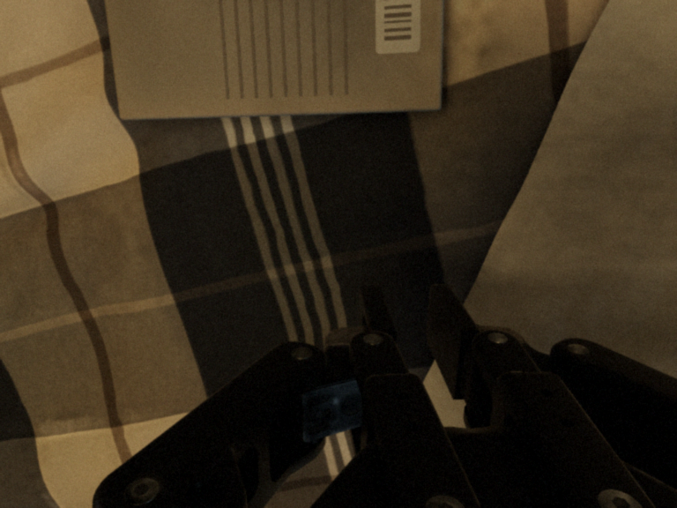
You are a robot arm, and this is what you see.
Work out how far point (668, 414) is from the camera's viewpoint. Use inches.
4.1 in
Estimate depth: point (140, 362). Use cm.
32.9 cm
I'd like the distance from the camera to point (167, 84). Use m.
0.259 m
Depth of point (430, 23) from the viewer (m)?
0.227 m
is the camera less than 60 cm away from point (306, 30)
Yes
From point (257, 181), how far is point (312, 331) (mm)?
98 mm
